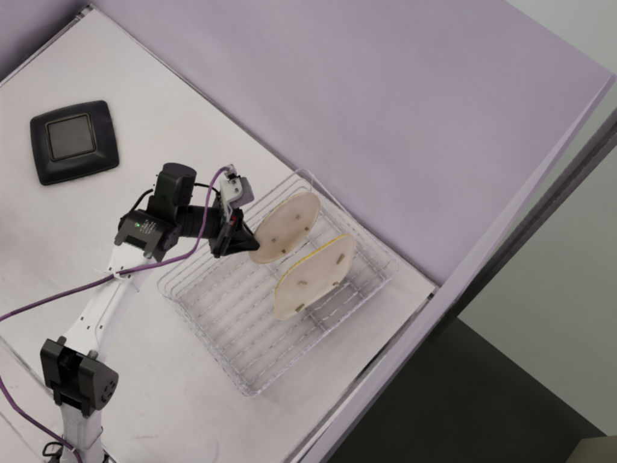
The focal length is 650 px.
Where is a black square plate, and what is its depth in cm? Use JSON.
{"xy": [84, 142], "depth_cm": 153.5}
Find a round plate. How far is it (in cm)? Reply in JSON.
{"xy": [281, 241], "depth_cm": 126.8}
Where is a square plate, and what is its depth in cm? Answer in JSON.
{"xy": [323, 263], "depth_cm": 126.2}
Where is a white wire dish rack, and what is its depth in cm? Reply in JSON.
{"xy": [311, 175], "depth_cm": 140.2}
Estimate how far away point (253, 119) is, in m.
1.507
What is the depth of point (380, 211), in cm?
136.6
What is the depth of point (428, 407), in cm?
208.4
